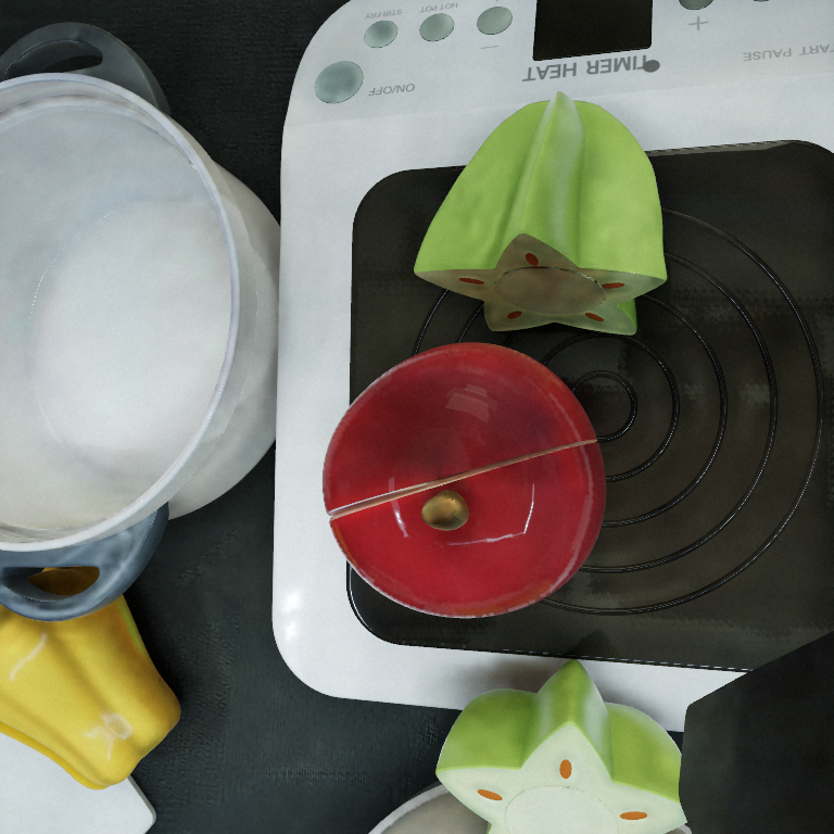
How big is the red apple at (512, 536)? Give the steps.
Actual size ≈ 4.6 cm
Edge pixels: (363, 579), (604, 510)
Size in pixels = √((604 - 363)² + (579 - 510)²) = 251 px
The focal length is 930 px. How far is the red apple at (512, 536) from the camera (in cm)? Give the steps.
Depth = focal length × actual size / size in pixels = 930 × 4.6 / 251 = 17.0 cm
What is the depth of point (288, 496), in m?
0.230
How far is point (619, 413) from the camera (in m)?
0.207
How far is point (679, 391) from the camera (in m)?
0.204
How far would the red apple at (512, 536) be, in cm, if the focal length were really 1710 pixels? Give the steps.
Depth = focal length × actual size / size in pixels = 1710 × 4.6 / 251 = 31.3 cm
